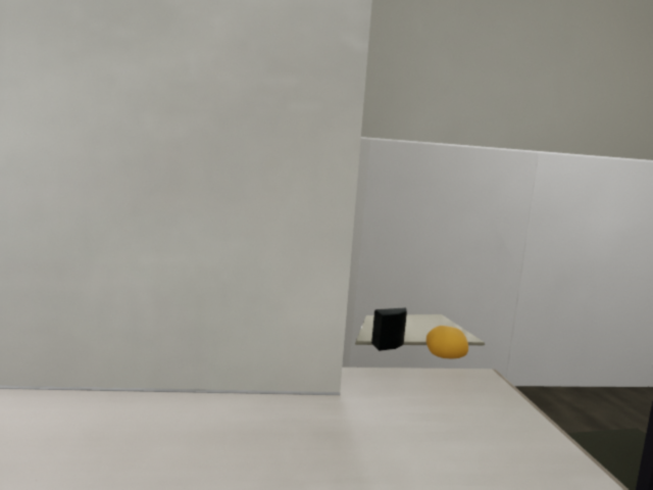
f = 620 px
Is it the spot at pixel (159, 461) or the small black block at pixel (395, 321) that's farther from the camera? the small black block at pixel (395, 321)
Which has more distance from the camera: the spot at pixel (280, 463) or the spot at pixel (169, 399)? the spot at pixel (169, 399)
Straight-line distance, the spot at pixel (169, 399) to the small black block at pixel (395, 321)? 16.4 cm
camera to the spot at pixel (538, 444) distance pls 31.4 cm
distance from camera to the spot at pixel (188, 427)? 30.3 cm
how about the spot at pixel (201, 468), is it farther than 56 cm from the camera no
